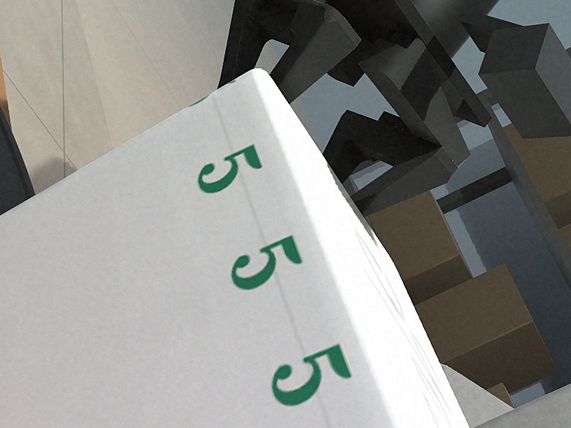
The camera is separated from the point at 63,42 by 185.0 centimeters.
The 3D distance between the point at 180,180 and the point at 431,425 comes to 13.1 centimeters.
Taking depth into account, the point at 263,0 and the point at 305,72 are 4.7 centimeters apart.
